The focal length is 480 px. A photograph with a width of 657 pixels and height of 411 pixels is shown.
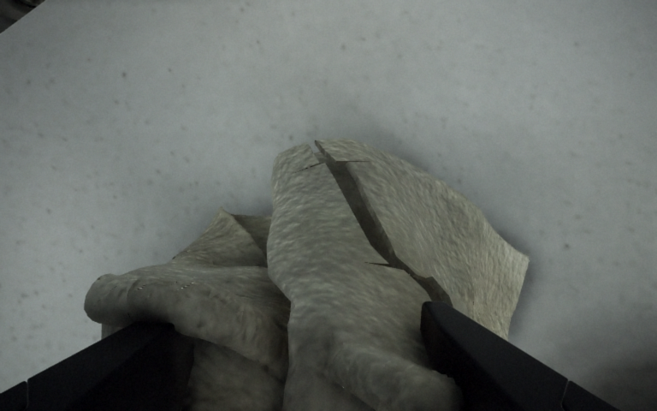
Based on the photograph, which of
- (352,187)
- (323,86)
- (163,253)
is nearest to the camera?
(352,187)

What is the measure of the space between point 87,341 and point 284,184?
0.124 m

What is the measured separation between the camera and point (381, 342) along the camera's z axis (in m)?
0.086

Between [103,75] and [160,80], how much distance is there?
28 mm

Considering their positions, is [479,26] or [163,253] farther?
[479,26]

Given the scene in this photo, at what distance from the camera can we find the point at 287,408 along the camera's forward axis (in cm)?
8.5

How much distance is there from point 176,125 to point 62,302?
0.303 ft

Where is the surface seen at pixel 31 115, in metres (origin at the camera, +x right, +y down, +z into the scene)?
(-0.142, -0.043, 0.230)

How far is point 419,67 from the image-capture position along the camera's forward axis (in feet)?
0.770

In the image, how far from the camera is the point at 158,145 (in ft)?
0.738

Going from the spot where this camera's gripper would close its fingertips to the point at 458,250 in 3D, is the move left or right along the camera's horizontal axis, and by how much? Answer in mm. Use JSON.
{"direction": "right", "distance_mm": 48}

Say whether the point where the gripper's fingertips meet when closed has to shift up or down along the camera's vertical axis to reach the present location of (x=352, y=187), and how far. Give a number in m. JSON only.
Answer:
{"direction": "up", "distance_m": 0.031}

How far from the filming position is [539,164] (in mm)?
220

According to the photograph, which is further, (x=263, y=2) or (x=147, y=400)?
(x=263, y=2)

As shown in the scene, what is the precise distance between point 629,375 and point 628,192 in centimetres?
7.9

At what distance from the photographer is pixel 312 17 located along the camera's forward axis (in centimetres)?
24.3

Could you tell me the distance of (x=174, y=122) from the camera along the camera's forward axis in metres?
0.228

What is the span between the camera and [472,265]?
16.6cm

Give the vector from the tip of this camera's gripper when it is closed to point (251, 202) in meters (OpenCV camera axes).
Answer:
(-0.030, -0.026, 0.119)

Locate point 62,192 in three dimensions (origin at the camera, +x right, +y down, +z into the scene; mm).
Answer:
(-121, -6, 219)

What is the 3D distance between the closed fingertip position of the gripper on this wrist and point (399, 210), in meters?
0.049

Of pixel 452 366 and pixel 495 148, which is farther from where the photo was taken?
pixel 495 148

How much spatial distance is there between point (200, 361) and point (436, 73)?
0.185 metres

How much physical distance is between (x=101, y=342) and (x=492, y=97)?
206 mm

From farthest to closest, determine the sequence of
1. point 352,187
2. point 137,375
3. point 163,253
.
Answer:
point 163,253 > point 352,187 > point 137,375

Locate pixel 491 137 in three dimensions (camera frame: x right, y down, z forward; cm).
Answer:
(7.6, -3.2, 22.4)

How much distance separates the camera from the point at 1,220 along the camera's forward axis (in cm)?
21.6
